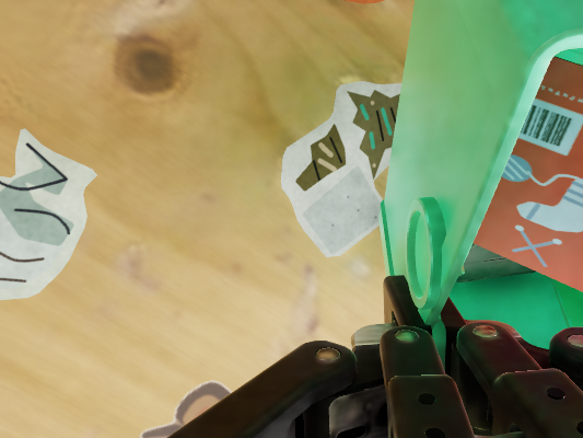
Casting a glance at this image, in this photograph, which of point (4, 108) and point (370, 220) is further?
point (370, 220)

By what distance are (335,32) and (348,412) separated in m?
0.141

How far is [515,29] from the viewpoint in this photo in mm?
63

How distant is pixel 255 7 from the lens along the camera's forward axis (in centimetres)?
19.1

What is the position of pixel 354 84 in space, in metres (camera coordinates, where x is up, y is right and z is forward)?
(0.051, 0.024, 0.204)

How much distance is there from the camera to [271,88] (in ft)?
0.647

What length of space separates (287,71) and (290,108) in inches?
0.53

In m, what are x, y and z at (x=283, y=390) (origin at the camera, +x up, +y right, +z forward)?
(-0.032, -0.001, 0.101)

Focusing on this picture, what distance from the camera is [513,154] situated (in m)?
0.123

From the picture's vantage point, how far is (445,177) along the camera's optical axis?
0.347ft

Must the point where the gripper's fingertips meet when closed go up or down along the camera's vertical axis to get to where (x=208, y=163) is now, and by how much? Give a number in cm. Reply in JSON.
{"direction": "up", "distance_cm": 4.6}

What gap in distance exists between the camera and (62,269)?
7.55 inches

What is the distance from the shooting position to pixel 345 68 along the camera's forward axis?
20.2cm

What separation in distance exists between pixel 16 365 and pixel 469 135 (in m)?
0.178

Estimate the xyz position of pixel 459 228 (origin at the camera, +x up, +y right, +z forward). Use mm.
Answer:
(-2, 30, 94)

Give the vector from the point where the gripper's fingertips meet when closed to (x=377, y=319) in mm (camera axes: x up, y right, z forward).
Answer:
(-17, 0, 61)

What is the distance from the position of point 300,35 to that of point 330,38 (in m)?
0.012

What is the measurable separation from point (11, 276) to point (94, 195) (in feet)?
0.129

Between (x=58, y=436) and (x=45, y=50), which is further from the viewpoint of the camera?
(x=58, y=436)

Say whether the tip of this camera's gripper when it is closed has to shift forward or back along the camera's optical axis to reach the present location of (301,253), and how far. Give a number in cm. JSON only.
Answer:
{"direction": "forward", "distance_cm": 4.8}

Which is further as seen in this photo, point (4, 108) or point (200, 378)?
point (200, 378)

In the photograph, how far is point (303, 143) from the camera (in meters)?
0.203

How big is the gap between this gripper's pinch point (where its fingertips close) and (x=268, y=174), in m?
0.073

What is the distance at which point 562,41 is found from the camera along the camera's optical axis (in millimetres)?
57

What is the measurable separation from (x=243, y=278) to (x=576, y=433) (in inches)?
5.65
